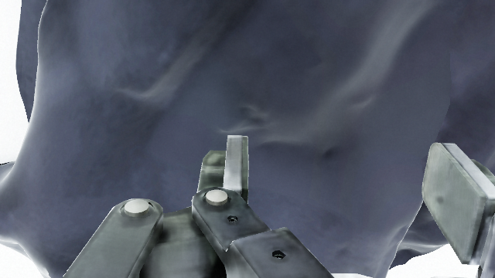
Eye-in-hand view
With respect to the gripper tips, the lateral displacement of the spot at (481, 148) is 3.3 inches to the right.
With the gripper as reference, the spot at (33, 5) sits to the left.
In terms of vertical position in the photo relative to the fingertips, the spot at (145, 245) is further down.
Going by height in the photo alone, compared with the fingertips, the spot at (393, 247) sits lower.
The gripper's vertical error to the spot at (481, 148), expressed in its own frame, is 1.1 inches down.
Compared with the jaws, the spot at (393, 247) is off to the right.
